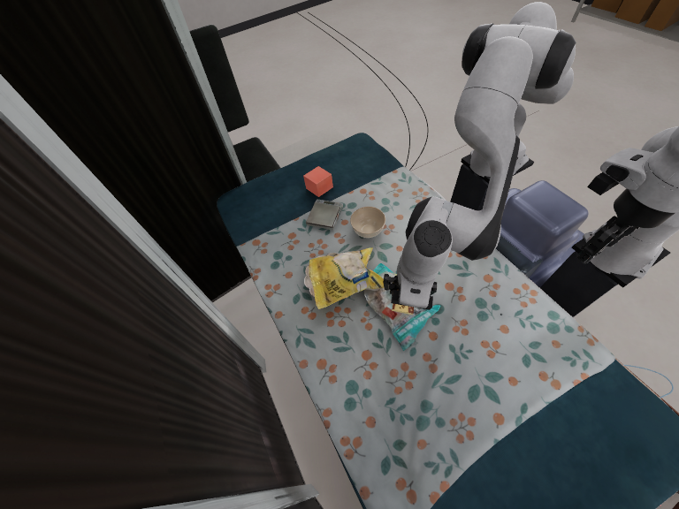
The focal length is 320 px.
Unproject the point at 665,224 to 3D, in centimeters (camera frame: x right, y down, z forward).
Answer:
(78.7, -7.2, 76.9)

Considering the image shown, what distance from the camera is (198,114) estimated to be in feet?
3.413

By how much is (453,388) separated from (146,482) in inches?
26.45

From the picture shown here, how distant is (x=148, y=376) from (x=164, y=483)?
6.19 inches

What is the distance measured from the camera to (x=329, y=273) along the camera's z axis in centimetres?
95.9

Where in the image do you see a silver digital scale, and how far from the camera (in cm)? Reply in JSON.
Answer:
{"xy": [319, 211], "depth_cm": 114.5}

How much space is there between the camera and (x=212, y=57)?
1.511 meters

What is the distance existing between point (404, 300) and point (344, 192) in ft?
2.075

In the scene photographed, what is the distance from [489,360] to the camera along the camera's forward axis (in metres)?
0.834

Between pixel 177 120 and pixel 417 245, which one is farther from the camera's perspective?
pixel 177 120

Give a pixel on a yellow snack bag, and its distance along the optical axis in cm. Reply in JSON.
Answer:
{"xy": [349, 275], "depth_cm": 93.5}

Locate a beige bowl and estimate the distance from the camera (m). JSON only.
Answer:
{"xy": [370, 220], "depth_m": 1.114}

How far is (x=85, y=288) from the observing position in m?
0.452

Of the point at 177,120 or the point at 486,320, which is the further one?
the point at 177,120

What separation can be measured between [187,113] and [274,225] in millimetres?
448

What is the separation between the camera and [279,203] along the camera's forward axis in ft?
3.970

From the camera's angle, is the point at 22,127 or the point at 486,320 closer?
the point at 22,127

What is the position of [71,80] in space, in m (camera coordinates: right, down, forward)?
(-0.676, -0.438, 0.802)

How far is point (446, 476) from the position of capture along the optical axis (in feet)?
2.313

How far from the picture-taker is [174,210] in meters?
1.212

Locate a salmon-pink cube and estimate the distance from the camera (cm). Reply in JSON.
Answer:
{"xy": [321, 185], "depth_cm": 117.8}
